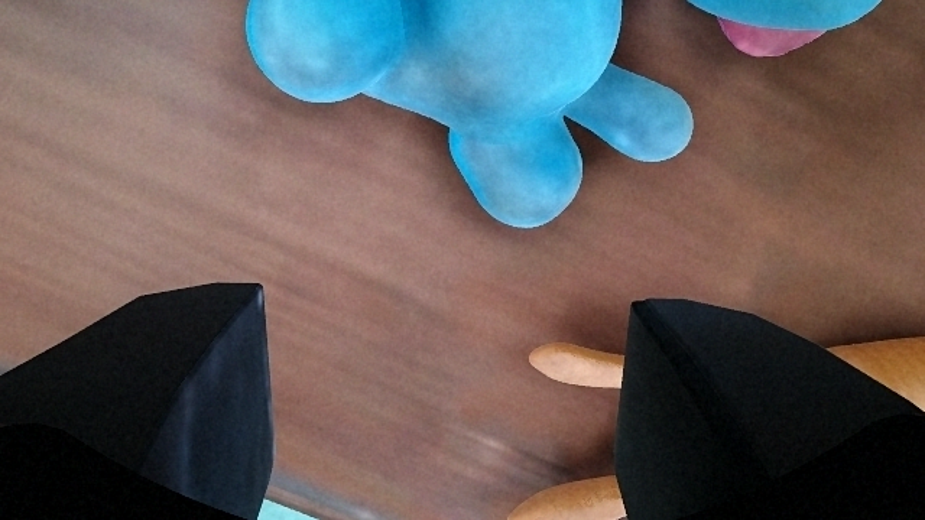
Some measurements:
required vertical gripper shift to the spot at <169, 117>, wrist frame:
up: 0.8 inches
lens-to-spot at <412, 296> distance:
5.6 inches
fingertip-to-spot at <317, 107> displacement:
left: 0.9 inches, up: 0.8 inches, forward: 2.1 inches
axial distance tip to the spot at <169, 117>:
2.1 inches
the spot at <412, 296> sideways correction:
left: 0.3 inches
